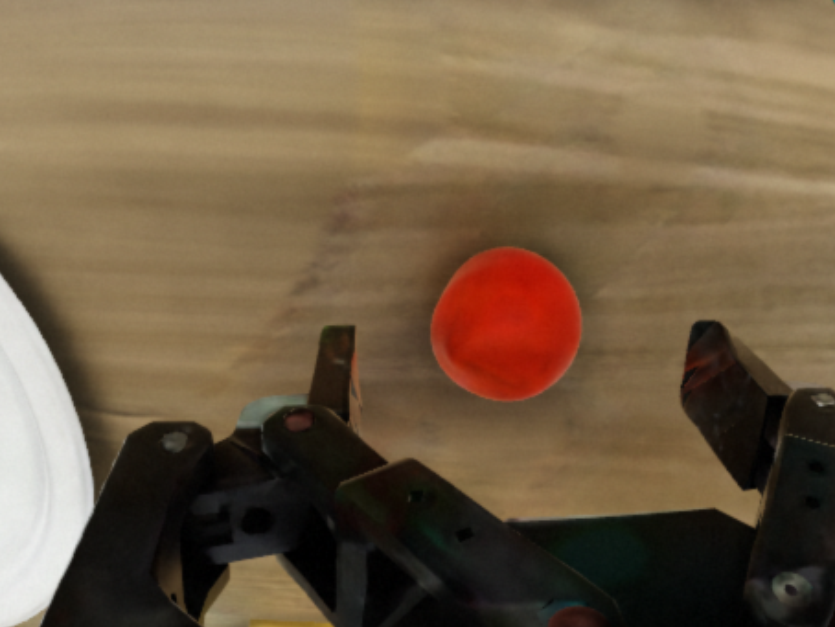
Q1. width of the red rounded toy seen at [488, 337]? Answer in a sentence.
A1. That'd be about 1.6 inches.

